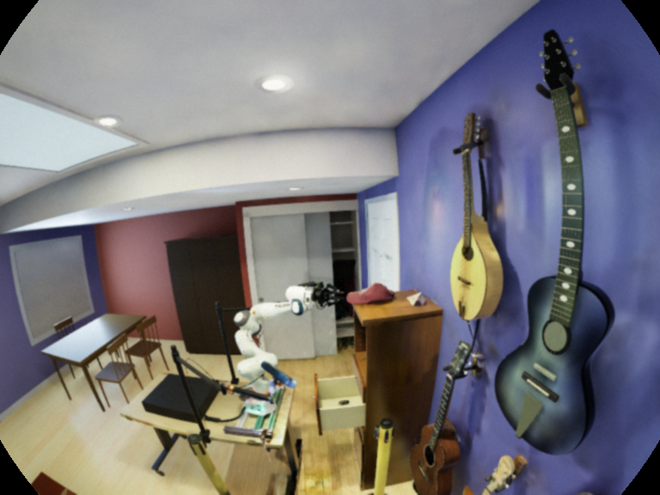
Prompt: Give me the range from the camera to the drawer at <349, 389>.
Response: 155.3 centimetres

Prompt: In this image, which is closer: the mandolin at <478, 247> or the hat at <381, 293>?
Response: the mandolin

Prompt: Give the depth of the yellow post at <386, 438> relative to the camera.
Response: 96.1 centimetres

